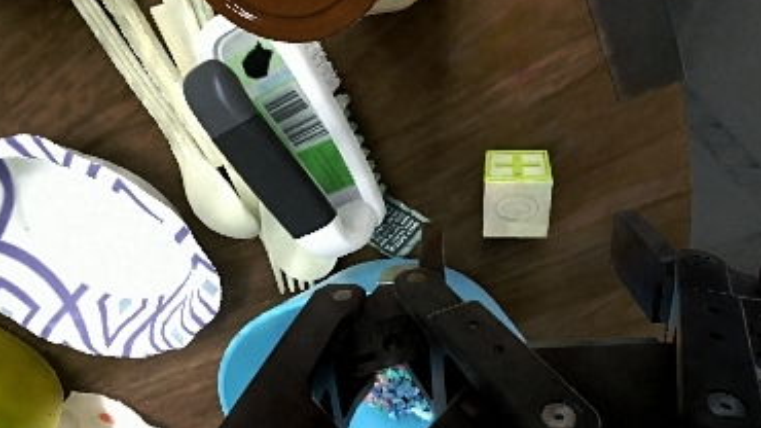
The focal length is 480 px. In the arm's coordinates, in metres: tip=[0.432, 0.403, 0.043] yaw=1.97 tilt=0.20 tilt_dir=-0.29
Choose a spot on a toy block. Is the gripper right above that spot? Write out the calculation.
Toy block: at (511, 188)
Spot straight below the gripper: (521, 189)
Offset right in the image ~ -0.004 m
Offset up in the image ~ 0.001 m
Image right, in the arm's axes = (cos(yaw), sin(yaw)) = (cos(1.97), sin(1.97)) = (-0.389, 0.921)
Image up, in the arm's axes = (-sin(yaw), cos(yaw)) = (-0.921, -0.389)
Move = offset right * image right + offset up * image up = -0.004 * (-0.389, 0.921) + 0.001 * (-0.921, -0.389) = (0.001, -0.004) m
Goal = tip + move = (0.432, 0.403) + (0.001, -0.004) = (0.433, 0.399) m
Distance to move = sqrt(0.001**2 + (-0.004)**2) = 0.004 m
Lined up (within 0.02 m)? 0.004 < 0.02, so yes
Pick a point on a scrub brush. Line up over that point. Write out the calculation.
Scrub brush: at (301, 173)
Spot straight below the gripper: (521, 189)
Offset right in the image ~ -0.079 m
Offset up in the image ~ 0.024 m
Image right, in the arm's axes = (cos(yaw), sin(yaw)) = (cos(1.97), sin(1.97)) = (-0.389, 0.921)
Image up, in the arm's axes = (-sin(yaw), cos(yaw)) = (-0.921, -0.389)
Move = offset right * image right + offset up * image up = -0.079 * (-0.389, 0.921) + 0.024 * (-0.921, -0.389) = (0.009, -0.082) m
Goal = tip + move = (0.432, 0.403) + (0.009, -0.082) = (0.441, 0.321) m
Distance to move = sqrt(0.009**2 + (-0.082)**2) = 0.082 m
Lined up to begin with (within 0.02 m)? 0.082 >= 0.02, so no
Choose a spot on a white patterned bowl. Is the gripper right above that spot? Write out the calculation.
White patterned bowl: at (11, 204)
Spot straight below the gripper: (521, 189)
Offset right in the image ~ -0.278 m
Offset up in the image ~ -0.025 m
Image right, in the arm's axes = (cos(yaw), sin(yaw)) = (cos(1.97), sin(1.97)) = (-0.389, 0.921)
Image up, in the arm's axes = (-sin(yaw), cos(yaw)) = (-0.921, -0.389)
Move = offset right * image right + offset up * image up = -0.278 * (-0.389, 0.921) + (-0.025) * (-0.921, -0.389) = (0.131, -0.246) m
Goal = tip + move = (0.432, 0.403) + (0.131, -0.246) = (0.563, 0.157) m
Distance to move = sqrt(0.131**2 + (-0.246)**2) = 0.279 m
Lined up (within 0.02 m)? 0.279 >= 0.02, so no
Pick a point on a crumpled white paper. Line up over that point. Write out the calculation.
Crumpled white paper: at (99, 424)
Spot straight below the gripper: (521, 189)
Offset right in the image ~ -0.317 m
Offset up in the image ~ -0.228 m
Image right, in the arm's axes = (cos(yaw), sin(yaw)) = (cos(1.97), sin(1.97)) = (-0.389, 0.921)
Image up, in the arm's axes = (-sin(yaw), cos(yaw)) = (-0.921, -0.389)
Move = offset right * image right + offset up * image up = -0.317 * (-0.389, 0.921) + (-0.228) * (-0.921, -0.389) = (0.333, -0.203) m
Goal = tip + move = (0.432, 0.403) + (0.333, -0.203) = (0.765, 0.200) m
Distance to move = sqrt(0.333**2 + (-0.203)**2) = 0.390 m
Lined up to begin with (within 0.02 m)? 0.390 >= 0.02, so no
